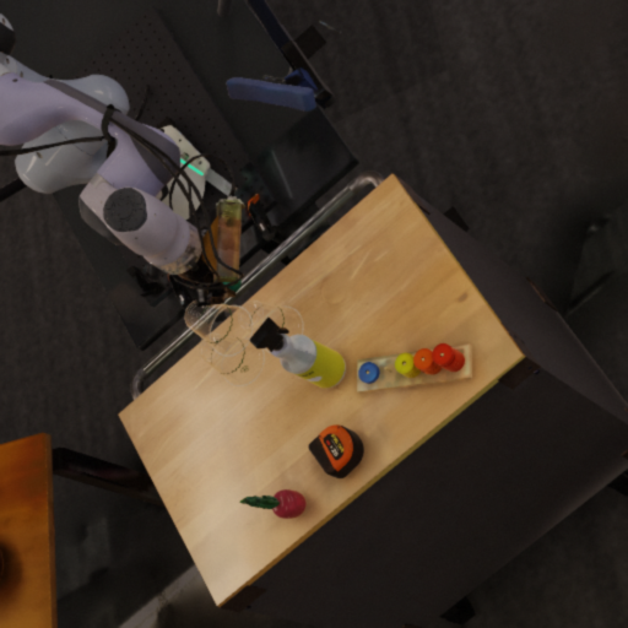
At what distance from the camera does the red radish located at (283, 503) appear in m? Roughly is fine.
Approx. 2.6 metres.
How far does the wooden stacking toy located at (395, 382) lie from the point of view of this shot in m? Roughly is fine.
Approx. 2.6 metres.
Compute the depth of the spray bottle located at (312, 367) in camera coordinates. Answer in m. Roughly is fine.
Approx. 2.6 metres.
